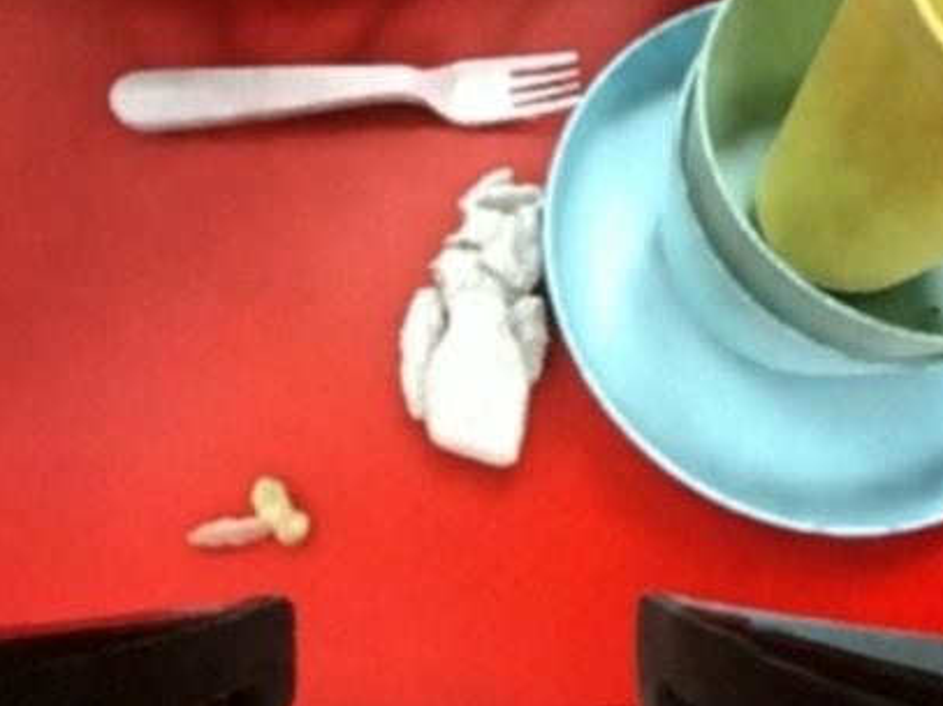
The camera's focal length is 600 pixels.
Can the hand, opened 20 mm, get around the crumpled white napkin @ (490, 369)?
No
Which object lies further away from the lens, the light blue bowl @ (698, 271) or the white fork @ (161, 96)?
The more distant is the white fork.
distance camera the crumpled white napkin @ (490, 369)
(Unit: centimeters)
Approximately 17.3 cm.
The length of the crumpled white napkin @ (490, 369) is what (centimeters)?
Somewhere around 8.5 cm.
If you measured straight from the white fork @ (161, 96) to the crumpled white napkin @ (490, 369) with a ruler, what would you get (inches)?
Around 5.9 in, point to point.
